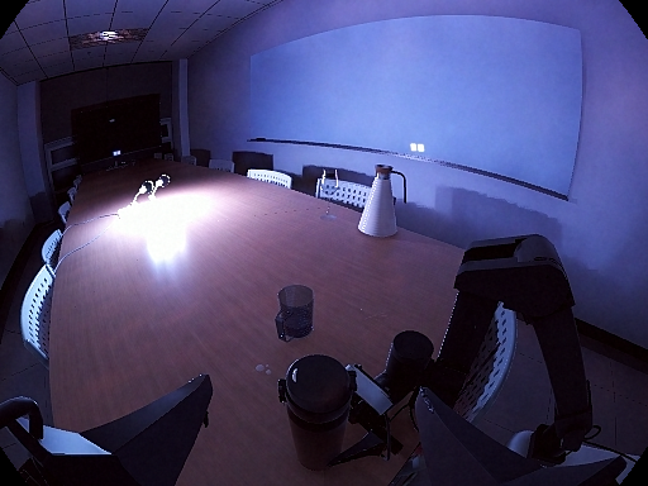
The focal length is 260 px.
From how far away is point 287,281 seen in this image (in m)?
0.737

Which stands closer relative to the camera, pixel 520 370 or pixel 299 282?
pixel 299 282

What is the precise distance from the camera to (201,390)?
0.275 ft

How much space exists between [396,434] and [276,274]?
1.803 ft

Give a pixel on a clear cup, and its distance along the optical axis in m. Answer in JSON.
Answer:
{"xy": [298, 323], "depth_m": 0.514}

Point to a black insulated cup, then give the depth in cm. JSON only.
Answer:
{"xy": [320, 389], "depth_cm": 19.9}

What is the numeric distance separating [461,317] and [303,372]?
0.599 ft

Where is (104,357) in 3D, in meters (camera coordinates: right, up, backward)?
(-0.498, -0.260, -0.410)

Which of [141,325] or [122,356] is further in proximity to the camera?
[141,325]

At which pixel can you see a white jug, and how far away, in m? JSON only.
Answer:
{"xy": [376, 208], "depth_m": 1.000}

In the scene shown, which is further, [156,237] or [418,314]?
[156,237]

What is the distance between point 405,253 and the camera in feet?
2.962

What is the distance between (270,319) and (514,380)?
4.820 feet

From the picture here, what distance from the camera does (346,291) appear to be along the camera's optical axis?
70.1cm

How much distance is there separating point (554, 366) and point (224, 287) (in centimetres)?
73.8

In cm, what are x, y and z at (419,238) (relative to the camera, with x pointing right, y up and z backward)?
(38.8, 1.8, -102.2)

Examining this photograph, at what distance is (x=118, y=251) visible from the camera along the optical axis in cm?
85.0

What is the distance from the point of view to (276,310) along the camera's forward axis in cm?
62.3

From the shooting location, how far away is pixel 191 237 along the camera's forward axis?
3.222ft

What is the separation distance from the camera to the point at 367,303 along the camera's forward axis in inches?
25.90
